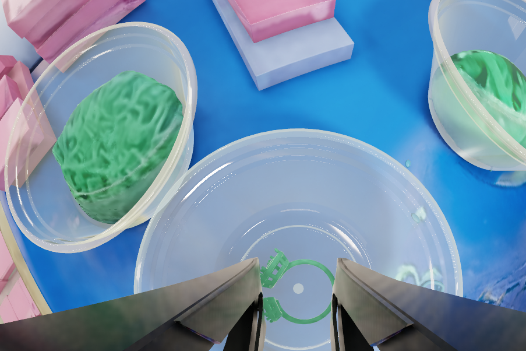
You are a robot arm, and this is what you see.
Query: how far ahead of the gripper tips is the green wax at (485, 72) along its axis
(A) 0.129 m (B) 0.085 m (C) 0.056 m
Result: B
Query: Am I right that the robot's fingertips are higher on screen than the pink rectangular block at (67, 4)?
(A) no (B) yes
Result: A
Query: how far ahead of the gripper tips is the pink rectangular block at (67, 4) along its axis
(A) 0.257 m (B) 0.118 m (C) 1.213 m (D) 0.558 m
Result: B
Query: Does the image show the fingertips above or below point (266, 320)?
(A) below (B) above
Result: B
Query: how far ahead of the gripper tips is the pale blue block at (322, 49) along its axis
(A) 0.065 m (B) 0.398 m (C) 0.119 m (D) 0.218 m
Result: C
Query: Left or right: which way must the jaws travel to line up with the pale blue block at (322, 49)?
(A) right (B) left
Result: A
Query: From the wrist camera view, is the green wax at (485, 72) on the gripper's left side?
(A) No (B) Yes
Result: A
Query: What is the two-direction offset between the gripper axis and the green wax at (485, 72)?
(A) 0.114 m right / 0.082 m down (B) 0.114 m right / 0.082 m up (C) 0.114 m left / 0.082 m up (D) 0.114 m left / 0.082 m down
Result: B
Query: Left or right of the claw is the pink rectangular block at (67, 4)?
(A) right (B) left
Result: B
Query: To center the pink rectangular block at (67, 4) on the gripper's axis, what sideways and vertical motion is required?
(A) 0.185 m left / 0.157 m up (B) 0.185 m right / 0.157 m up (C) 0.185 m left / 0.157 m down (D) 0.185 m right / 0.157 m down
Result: A
